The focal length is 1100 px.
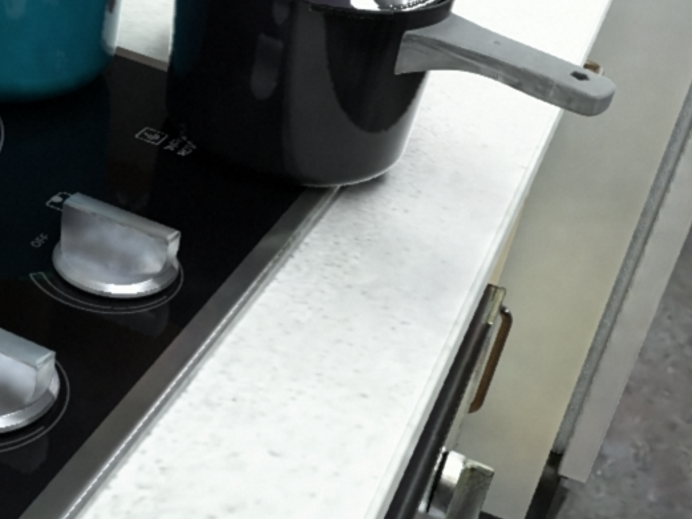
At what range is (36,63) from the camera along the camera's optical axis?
43.1cm

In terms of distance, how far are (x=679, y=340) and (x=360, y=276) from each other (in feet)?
5.932

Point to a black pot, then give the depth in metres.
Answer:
(291, 109), 0.414 metres

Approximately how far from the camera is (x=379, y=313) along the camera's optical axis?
38.7 cm

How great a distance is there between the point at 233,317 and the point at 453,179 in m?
0.160

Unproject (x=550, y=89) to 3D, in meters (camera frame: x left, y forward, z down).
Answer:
(-0.073, 0.395, -0.061)

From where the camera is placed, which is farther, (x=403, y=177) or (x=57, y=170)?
(x=403, y=177)

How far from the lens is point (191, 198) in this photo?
0.416 meters

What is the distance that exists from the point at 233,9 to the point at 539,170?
942 mm

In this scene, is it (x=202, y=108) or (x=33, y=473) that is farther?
(x=202, y=108)

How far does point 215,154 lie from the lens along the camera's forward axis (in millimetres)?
434

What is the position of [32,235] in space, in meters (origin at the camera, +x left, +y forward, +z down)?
(0.108, 0.373, -0.008)

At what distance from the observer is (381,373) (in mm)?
359

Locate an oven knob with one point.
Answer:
[464, 499]

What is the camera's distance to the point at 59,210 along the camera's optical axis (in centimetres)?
39.0

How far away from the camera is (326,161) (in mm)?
429

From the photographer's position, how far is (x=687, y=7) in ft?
3.837

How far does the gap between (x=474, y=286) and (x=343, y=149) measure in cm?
7.3

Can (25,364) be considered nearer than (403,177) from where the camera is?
Yes
